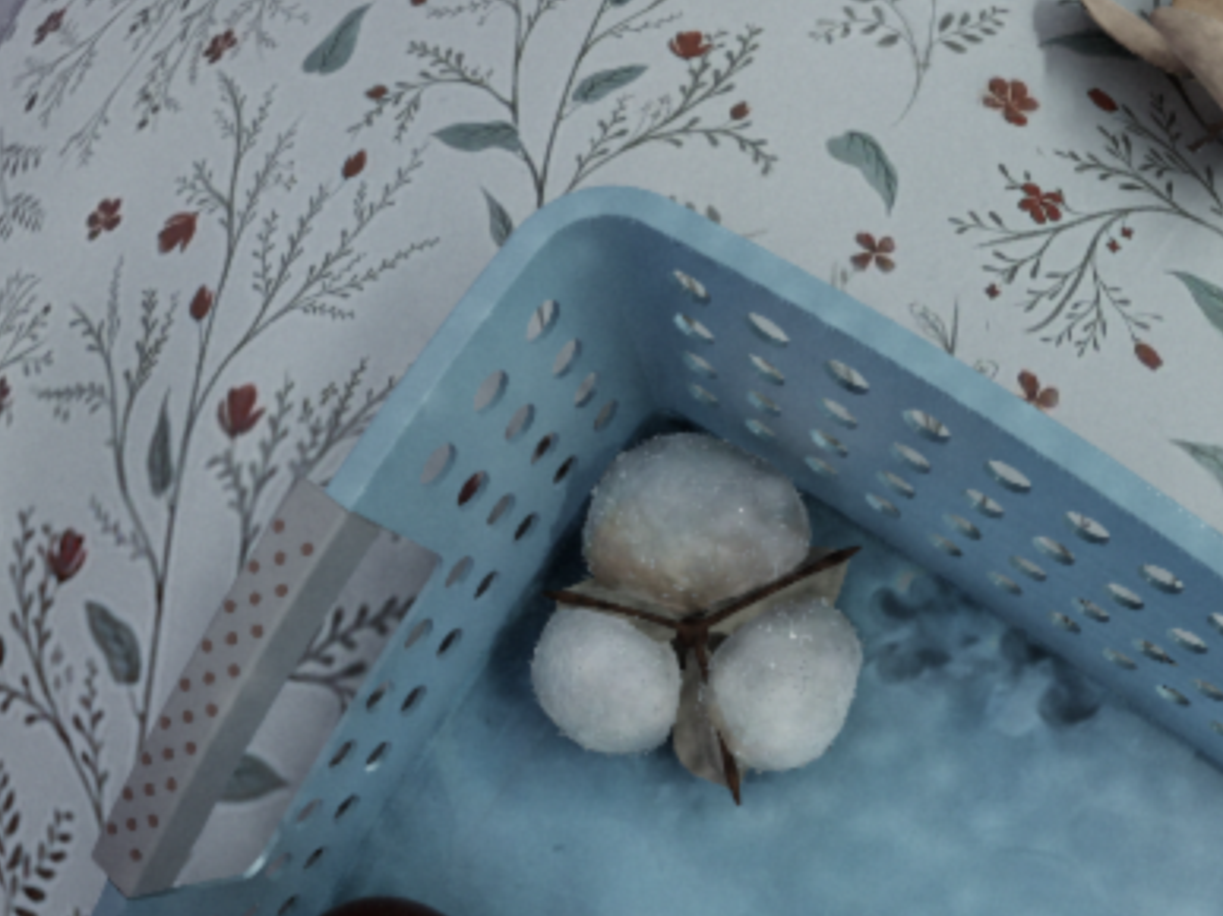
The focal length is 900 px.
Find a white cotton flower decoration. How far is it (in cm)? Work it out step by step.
Location: (703, 589)
Edge pixels: (646, 754), (786, 473)
Size in pixels = √((786 - 646)² + (754 - 473)²) = 314 px
True size ≈ 6.5 cm
Depth = focal length · true size / size in pixels = 900 · 6.5 / 314 = 18.6 cm
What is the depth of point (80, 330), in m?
0.231
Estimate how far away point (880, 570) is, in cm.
20.2
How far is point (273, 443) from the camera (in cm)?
21.9
